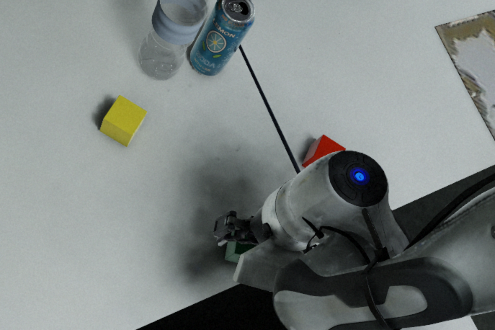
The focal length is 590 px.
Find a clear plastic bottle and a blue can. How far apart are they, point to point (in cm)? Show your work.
Clear plastic bottle: pixel (164, 52), depth ≈ 92.8 cm
Blue can: pixel (220, 47), depth ≈ 95.3 cm
Gap across the image ≈ 8.7 cm
Depth gap = 95.3 - 92.8 = 2.5 cm
Distance = sqrt(gap across the image^2 + depth gap^2) = sqrt(8.7^2 + 2.5^2) = 9.1 cm
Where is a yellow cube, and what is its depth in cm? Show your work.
Position in the image: (130, 113)
Edge pixels: (112, 138), (133, 103)
Size in the image = sqrt((133 - 112)^2 + (138 - 103)^2) = 41 px
Physical size ≈ 6.8 cm
Distance = focal length * physical size / size in the image = 590 * 6.8 / 41 = 97.9 cm
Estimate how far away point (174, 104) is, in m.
1.00
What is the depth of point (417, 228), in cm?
204.9
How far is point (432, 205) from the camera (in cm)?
210.4
